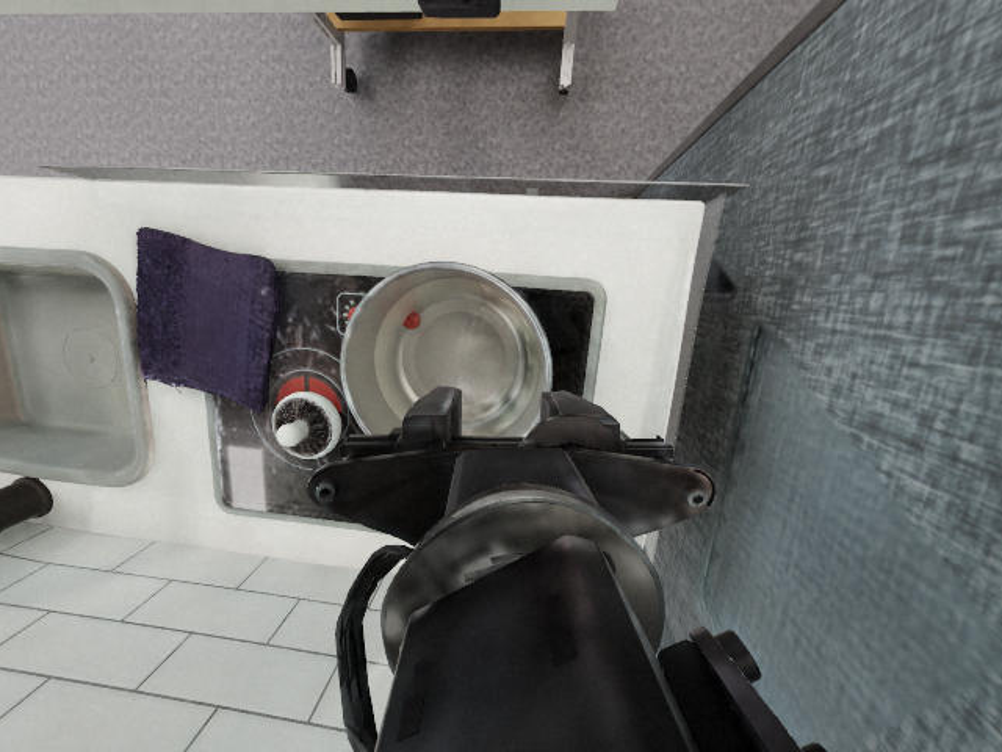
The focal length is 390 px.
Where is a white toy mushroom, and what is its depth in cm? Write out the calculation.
Location: (309, 428)
Edges: (272, 425), (341, 425)
Size in pixels = 341 - 272 = 69 px
Actual size ≈ 4.8 cm
Distance from the camera = focal length × actual size / size in pixels = 390 × 4.8 / 69 = 27.1 cm
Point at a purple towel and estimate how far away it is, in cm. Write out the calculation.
Location: (226, 320)
Edges: (192, 388), (211, 247)
Size in pixels = √((211 - 192)² + (388 - 247)²) = 142 px
Actual size ≈ 9.9 cm
Distance from the camera = focal length × actual size / size in pixels = 390 × 9.9 / 142 = 27.2 cm
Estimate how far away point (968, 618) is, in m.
0.147
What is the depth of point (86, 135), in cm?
91.8
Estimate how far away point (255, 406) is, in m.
0.273
